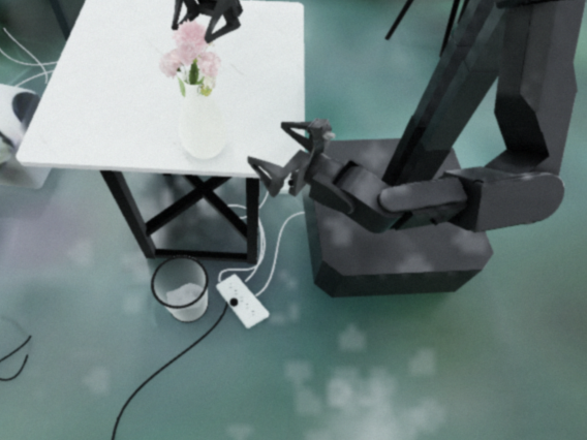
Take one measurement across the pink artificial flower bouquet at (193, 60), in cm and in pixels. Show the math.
Physical size ≈ 9.6 cm
Opposite edges: (172, 50), (217, 72)
Size in the image = √((217 - 172)² + (72 - 50)²) = 50 px
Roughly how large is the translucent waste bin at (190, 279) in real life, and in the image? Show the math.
Physical size ≈ 18.5 cm
Opposite edges: (150, 289), (206, 289)
Size in the image = 206 - 150 = 56 px
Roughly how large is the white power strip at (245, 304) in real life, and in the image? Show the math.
Physical size ≈ 21.6 cm
Opposite edges: (225, 278), (258, 322)
Size in the image = √((258 - 225)² + (322 - 278)²) = 55 px
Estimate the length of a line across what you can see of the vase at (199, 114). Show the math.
Physical size ≈ 9.2 cm
Opposite edges: (179, 114), (222, 114)
Size in the image = 222 - 179 = 43 px
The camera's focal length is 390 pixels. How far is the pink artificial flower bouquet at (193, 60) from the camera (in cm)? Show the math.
Depth = focal length · physical size / size in the image = 390 · 9.6 / 50 = 74.9 cm
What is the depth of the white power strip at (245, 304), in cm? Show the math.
Depth = focal length · physical size / size in the image = 390 · 21.6 / 55 = 153.2 cm
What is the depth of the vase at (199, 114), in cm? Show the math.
Depth = focal length · physical size / size in the image = 390 · 9.2 / 43 = 83.4 cm
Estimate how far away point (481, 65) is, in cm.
89.7
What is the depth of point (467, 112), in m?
1.018
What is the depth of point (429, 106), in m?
1.120
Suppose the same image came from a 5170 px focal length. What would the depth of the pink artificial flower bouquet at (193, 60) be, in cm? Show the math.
Depth = focal length · physical size / size in the image = 5170 · 9.6 / 50 = 992.6 cm
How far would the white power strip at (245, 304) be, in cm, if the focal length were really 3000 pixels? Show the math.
Depth = focal length · physical size / size in the image = 3000 · 21.6 / 55 = 1178.2 cm
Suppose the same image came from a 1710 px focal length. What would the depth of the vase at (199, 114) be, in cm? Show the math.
Depth = focal length · physical size / size in the image = 1710 · 9.2 / 43 = 365.9 cm
